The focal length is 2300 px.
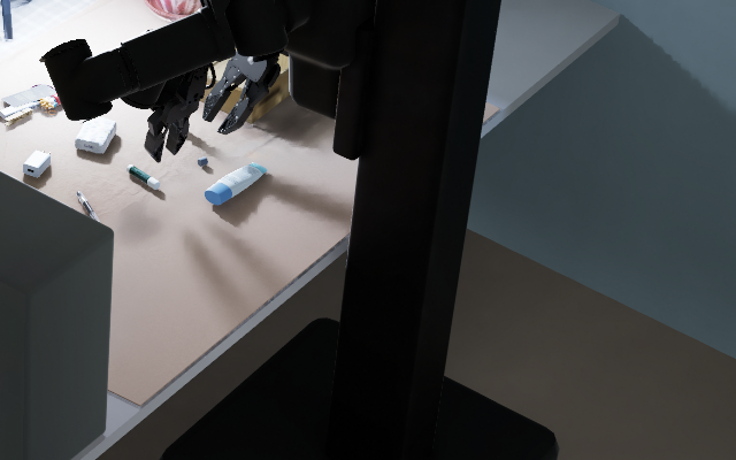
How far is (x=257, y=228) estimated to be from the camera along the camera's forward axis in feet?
13.706

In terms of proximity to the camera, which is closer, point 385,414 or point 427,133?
point 427,133

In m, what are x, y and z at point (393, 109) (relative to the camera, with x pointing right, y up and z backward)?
(0.044, 0.202, -3.881)

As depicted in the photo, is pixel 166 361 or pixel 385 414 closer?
pixel 166 361

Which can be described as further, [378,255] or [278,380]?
[278,380]

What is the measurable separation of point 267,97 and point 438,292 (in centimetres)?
58.0

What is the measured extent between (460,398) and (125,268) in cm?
85.1

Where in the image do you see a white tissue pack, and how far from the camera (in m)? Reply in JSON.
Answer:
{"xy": [94, 142], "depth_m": 4.296}

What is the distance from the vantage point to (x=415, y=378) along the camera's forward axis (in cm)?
420.7

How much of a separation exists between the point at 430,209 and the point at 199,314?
1.435 feet

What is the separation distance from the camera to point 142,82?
368.1 centimetres

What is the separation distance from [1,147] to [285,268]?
0.614m

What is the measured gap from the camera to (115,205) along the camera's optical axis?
165.00 inches

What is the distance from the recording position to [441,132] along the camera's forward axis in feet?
12.629

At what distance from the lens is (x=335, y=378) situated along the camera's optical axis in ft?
14.091

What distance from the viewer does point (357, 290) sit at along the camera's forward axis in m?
4.144

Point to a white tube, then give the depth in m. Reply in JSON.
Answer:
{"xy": [240, 181], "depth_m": 4.242}

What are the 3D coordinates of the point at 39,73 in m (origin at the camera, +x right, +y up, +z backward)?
(-0.641, 0.306, -4.498)

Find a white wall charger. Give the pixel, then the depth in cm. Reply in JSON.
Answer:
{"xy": [32, 168], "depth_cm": 422.2}

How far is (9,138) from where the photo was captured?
4.320 metres
